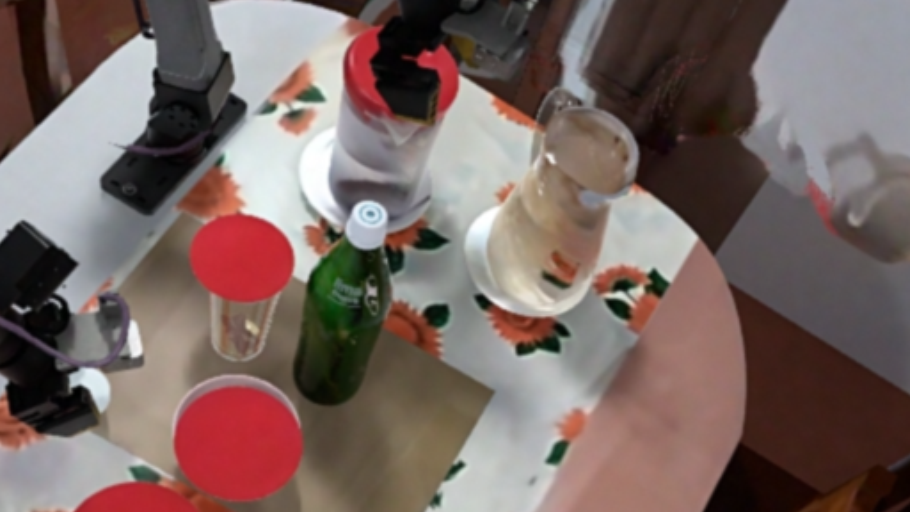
Q: distance the tumbler near (240, 324) and the translucent beige pitcher near (562, 180)
I need it in m. Number only.
A: 0.37
Q: Quick one: depth of the green glass bottle near (347, 312), in m? Number only.
A: 1.31
Q: Set the gripper width for the translucent beige pitcher near (562, 180): how wide is it, in m? Number only.
A: 0.11
Q: What gripper opening do I need for the red-lidded tub near (221, 424), in m? Number only.
A: 0.12
Q: The green glass bottle near (347, 312) and the red-lidded tub near (221, 424): distance, in m? Number only.
A: 0.18
Q: Confirm or deny: the flat red plastic lid near (231, 271) is wider than 0.26 metres.
A: No.
Q: Between the red lidded pitcher near (399, 175) and the flat red plastic lid near (231, 271), how far is it, in m? Number only.
A: 0.25
Q: Along the viewing direction, how far away is the tumbler, in m? Number only.
A: 1.41
